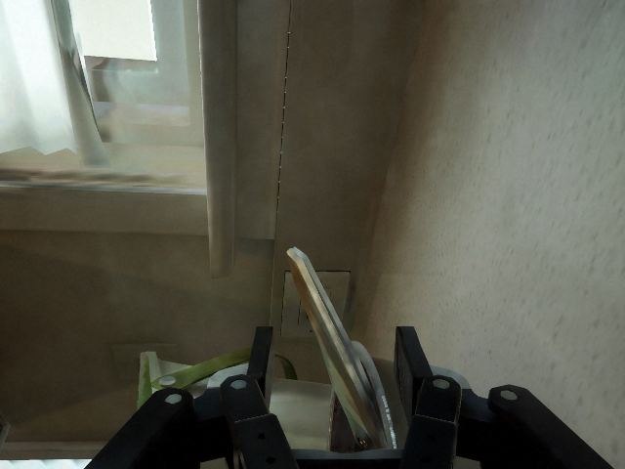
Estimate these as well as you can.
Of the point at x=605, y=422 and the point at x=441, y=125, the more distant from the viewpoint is the point at x=441, y=125.
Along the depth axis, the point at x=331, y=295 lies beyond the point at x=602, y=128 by 0.432 m.
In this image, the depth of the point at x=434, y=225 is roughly 0.385 m.
